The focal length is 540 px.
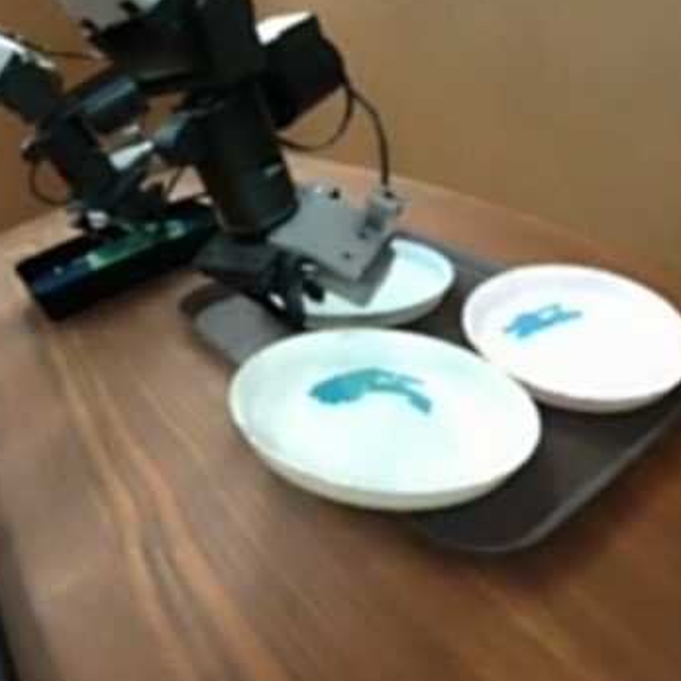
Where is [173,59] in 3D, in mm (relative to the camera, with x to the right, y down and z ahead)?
(-91, -159, 268)

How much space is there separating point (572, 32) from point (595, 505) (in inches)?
24.20

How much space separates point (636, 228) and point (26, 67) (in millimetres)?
716

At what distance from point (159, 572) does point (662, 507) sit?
0.29 metres

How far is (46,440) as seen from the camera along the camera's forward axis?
0.38 metres

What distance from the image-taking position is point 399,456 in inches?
11.55

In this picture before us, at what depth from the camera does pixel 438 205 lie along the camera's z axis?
0.79 meters

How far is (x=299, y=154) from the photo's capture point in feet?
3.94

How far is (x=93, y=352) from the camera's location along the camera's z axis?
0.48 m

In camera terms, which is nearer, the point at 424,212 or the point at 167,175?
the point at 424,212

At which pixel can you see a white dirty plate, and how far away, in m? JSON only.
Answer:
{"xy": [470, 426], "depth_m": 0.327}

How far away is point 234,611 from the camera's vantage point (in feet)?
0.78

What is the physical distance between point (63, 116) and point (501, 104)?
1.859ft

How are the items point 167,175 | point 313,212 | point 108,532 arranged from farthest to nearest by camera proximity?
1. point 167,175
2. point 313,212
3. point 108,532

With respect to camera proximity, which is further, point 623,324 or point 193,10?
point 623,324

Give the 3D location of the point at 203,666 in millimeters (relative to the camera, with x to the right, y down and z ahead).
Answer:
(-67, 146, 212)

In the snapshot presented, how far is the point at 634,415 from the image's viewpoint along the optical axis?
345 millimetres

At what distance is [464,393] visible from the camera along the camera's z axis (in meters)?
0.37
